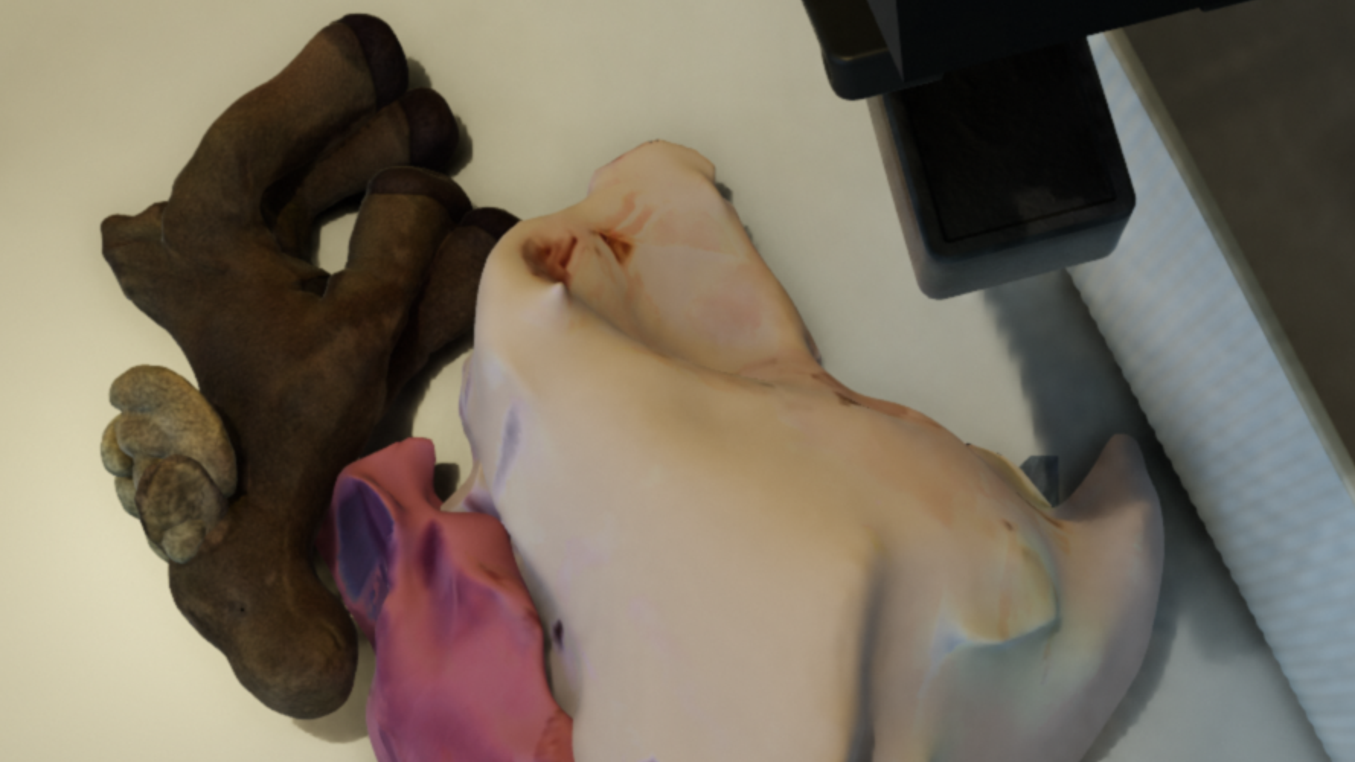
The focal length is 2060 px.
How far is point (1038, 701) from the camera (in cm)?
65.6
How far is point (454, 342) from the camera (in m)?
0.723
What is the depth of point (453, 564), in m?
0.656
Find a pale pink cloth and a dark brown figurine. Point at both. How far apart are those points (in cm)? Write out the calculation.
Pale pink cloth: at (668, 485), depth ≈ 61.8 cm
Dark brown figurine: at (305, 398), depth ≈ 66.0 cm
Difference across the image ≈ 12.1 cm
Depth difference = 66.0 - 61.8 = 4.2 cm
Distance = √(difference across the image² + depth difference²) = √(12.1² + 4.2²) = 12.8 cm
